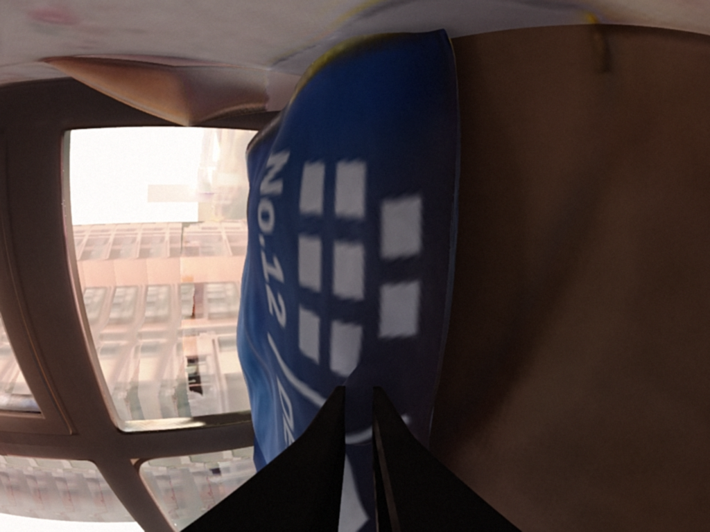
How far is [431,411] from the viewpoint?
0.134 metres

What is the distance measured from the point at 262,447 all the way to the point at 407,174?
291mm

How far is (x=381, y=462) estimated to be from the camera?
0.066m

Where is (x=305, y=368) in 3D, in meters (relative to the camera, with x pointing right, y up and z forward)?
(-0.020, -0.041, 0.126)

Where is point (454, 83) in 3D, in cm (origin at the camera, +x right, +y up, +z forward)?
(3.7, 6.8, 10.4)

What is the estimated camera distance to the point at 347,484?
126 millimetres

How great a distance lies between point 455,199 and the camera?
4.65 inches

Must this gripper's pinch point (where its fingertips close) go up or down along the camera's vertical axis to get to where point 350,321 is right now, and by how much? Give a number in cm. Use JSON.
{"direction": "up", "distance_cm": 2.6}

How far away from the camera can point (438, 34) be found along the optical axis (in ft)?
0.352

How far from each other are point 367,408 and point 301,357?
4.0 cm

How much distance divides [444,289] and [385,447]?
5.3cm

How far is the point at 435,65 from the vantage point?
11.0 centimetres

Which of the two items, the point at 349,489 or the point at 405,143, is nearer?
the point at 405,143

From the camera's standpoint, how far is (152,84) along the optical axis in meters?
0.182

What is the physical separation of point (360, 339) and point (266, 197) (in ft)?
0.260

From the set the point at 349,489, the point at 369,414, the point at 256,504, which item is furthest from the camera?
the point at 349,489

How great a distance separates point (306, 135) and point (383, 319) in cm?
8.7

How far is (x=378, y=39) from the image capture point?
12.4 cm

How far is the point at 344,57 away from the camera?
13.3cm

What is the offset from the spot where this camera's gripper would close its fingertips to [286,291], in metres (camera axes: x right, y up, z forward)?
(-0.031, 0.034, 0.035)

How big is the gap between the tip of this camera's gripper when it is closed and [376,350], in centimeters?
1.8

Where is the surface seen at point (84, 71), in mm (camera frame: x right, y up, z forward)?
(-193, 139, 144)

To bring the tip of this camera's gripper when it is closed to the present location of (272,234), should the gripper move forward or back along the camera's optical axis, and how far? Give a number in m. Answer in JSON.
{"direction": "forward", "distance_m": 0.038}

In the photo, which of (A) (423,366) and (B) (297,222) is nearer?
(A) (423,366)

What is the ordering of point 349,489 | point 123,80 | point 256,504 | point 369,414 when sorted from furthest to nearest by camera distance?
point 123,80, point 349,489, point 369,414, point 256,504

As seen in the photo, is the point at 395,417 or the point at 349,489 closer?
the point at 395,417
